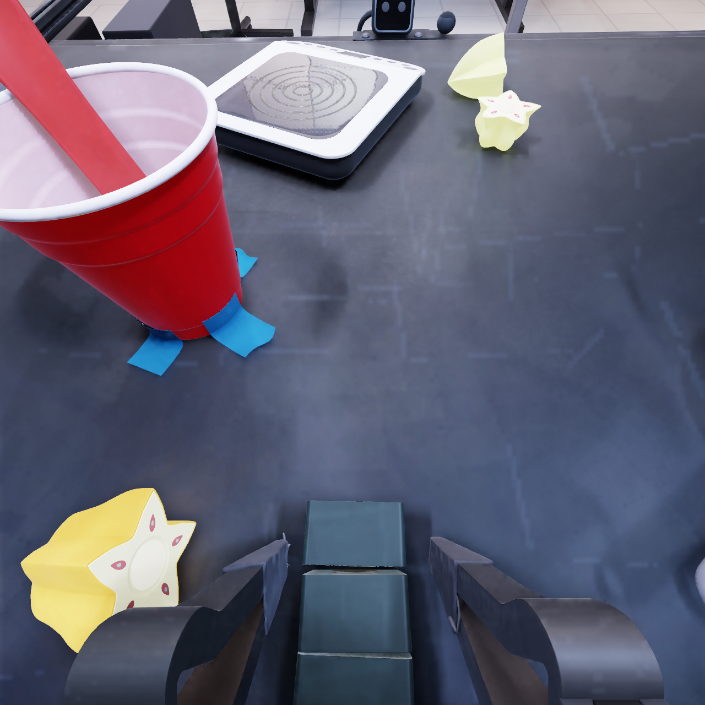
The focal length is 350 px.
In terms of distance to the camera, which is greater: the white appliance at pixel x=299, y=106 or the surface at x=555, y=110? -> The surface at x=555, y=110 is more distant.
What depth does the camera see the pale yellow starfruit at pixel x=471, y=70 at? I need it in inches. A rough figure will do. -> That's 13 in.
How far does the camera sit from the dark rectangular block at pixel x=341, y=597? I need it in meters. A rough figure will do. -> Roughly 0.12 m.
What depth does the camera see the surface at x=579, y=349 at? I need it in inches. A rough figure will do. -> 8 in.
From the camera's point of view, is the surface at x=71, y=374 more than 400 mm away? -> No.
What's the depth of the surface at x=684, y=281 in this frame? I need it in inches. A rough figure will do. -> The surface at x=684, y=281 sits about 9 in away.
